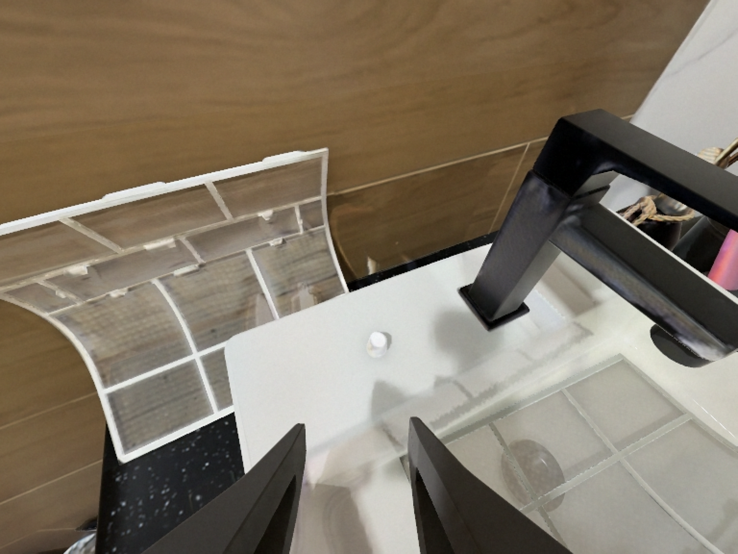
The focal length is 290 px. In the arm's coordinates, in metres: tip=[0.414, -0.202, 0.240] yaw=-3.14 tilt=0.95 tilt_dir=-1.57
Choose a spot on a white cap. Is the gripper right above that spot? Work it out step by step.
White cap: at (376, 351)
Going straight down, the gripper lands at: (358, 481)
Offset right in the image ≈ 0.010 m
Offset up in the image ≈ 0.067 m
Image right, in the arm's axes = (cos(yaw), sin(yaw)) = (cos(-3.14), sin(-3.14)) = (-1.000, -0.002)
Image up, in the arm's axes = (-sin(yaw), cos(yaw)) = (0.002, -1.000)
Move = offset right × image right + offset up × image up = 0.010 × (-1.000, -0.002) + 0.067 × (0.002, -1.000) = (-0.010, -0.067) m
New position = tip + move = (0.414, -0.202) + (-0.010, -0.067) = (0.404, -0.269) m
Distance to move = √((-0.010)² + (-0.067)²) = 0.068 m
Lined up (within 0.02 m)? 0.068 ≥ 0.02, so no
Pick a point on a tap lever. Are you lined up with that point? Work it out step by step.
Tap lever: at (640, 154)
Going straight down, the gripper lands at: (358, 481)
Offset right in the image ≈ 0.111 m
Offset up in the image ≈ 0.092 m
Image right, in the arm's axes = (cos(yaw), sin(yaw)) = (cos(-3.14), sin(-3.14)) = (-1.000, -0.002)
Image up, in the arm's axes = (-sin(yaw), cos(yaw)) = (0.002, -1.000)
Move = offset right × image right + offset up × image up = 0.111 × (-1.000, -0.002) + 0.092 × (0.002, -1.000) = (-0.111, -0.092) m
New position = tip + move = (0.414, -0.202) + (-0.111, -0.092) = (0.303, -0.294) m
Distance to move = √((-0.111)² + (-0.092)²) = 0.144 m
Lined up (within 0.02 m)? 0.144 ≥ 0.02, so no
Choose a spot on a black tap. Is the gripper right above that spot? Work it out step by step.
Black tap: at (579, 219)
Going straight down, the gripper lands at: (358, 481)
Offset right in the image ≈ 0.111 m
Offset up in the image ≈ 0.097 m
Image right, in the arm's axes = (cos(yaw), sin(yaw)) = (cos(-3.14), sin(-3.14)) = (-1.000, -0.002)
Image up, in the arm's axes = (-sin(yaw), cos(yaw)) = (0.002, -1.000)
Move = offset right × image right + offset up × image up = 0.111 × (-1.000, -0.002) + 0.097 × (0.002, -1.000) = (-0.111, -0.097) m
New position = tip + move = (0.414, -0.202) + (-0.111, -0.097) = (0.303, -0.299) m
Distance to move = √((-0.111)² + (-0.097)²) = 0.147 m
Lined up (within 0.02 m)? 0.147 ≥ 0.02, so no
